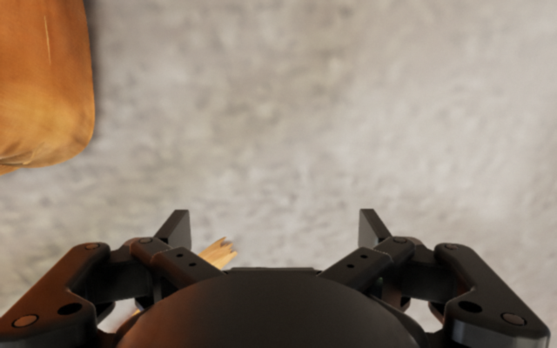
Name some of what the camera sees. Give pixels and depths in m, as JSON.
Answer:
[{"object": "long golden husk", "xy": [214, 256], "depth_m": 0.351}]

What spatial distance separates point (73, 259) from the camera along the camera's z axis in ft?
0.439

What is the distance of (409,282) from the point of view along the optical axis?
5.79 inches

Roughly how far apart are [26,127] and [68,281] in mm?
182

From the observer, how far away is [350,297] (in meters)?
0.072

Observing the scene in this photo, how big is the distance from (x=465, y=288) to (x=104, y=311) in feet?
0.412

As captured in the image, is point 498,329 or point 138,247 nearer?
point 498,329

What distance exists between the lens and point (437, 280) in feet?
0.469

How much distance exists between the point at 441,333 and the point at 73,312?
102 mm

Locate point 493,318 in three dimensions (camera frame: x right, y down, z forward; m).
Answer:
(0.055, 0.037, 0.099)

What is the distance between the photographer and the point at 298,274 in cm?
7.5

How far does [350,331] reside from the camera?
6.1 centimetres

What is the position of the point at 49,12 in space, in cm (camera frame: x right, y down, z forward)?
(-14.0, -9.9, 23.7)

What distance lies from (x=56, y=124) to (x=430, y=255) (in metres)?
0.250

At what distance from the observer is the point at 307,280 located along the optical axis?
0.073 metres

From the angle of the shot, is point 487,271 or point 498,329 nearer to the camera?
point 498,329

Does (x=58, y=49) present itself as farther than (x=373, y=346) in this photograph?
Yes

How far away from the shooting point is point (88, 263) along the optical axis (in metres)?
0.133
